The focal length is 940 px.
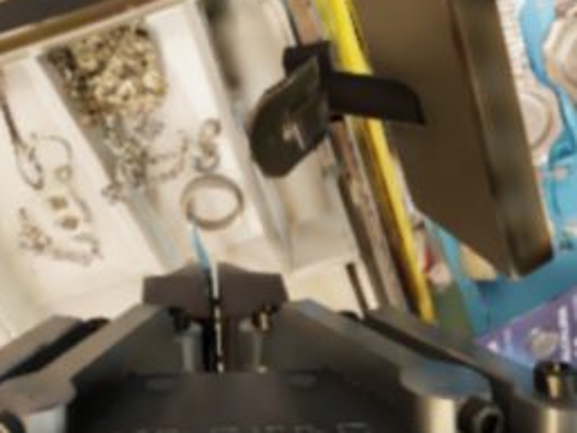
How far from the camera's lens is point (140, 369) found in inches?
5.62

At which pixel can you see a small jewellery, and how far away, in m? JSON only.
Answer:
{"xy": [55, 256], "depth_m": 0.274}

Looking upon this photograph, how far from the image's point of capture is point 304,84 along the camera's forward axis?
20.7 centimetres

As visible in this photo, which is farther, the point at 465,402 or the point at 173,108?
the point at 173,108

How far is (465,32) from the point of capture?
0.17 m

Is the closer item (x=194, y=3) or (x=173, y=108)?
(x=194, y=3)

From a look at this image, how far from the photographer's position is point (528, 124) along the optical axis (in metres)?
0.31

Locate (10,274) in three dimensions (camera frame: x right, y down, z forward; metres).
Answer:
(-0.081, 0.017, 0.273)

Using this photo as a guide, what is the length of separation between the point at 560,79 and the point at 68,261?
165mm

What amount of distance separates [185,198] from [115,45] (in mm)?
50

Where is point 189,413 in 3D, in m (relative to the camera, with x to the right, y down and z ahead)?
(-0.013, 0.026, 0.128)

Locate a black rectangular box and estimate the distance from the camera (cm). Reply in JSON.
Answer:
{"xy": [495, 207], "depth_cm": 19.2}

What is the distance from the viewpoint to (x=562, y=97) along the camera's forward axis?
1.041 feet

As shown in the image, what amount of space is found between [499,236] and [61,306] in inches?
5.59

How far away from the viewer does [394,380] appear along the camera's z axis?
13.0 centimetres

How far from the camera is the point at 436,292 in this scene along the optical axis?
0.38 meters

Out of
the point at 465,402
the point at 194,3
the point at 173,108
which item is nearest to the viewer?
the point at 465,402

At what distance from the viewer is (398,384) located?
5.07 inches
